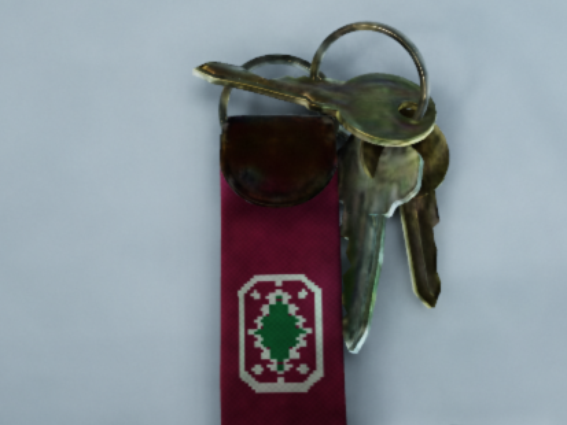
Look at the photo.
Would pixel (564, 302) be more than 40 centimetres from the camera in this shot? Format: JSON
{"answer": false}
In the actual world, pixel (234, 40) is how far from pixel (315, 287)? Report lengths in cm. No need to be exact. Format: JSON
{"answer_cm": 7}
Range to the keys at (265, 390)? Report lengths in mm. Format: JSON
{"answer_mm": 189}
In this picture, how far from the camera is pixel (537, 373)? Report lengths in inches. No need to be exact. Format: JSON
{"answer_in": 8}
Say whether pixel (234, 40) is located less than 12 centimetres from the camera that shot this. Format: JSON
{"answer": false}
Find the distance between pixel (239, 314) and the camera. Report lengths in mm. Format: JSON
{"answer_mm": 194}
